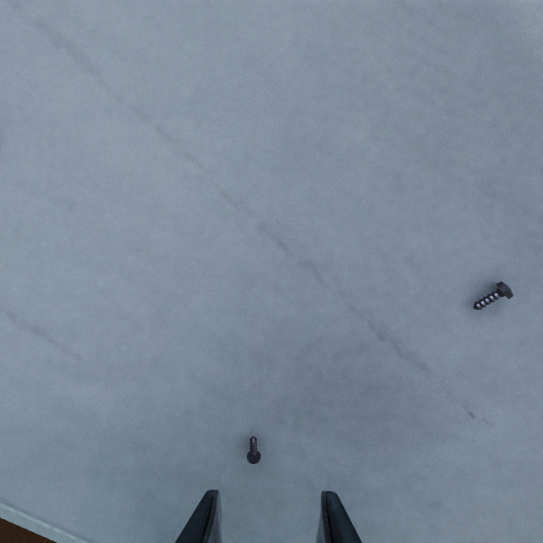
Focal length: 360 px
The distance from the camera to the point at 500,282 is 9 cm.
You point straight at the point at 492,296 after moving 5 cm to the right and 6 cm up.
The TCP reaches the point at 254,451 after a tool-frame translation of 0 cm to the left, 0 cm up and 2 cm forward.
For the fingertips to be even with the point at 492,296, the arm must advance 1 cm.
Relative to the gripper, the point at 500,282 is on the right.
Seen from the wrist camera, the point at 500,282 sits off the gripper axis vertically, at 6 cm up.
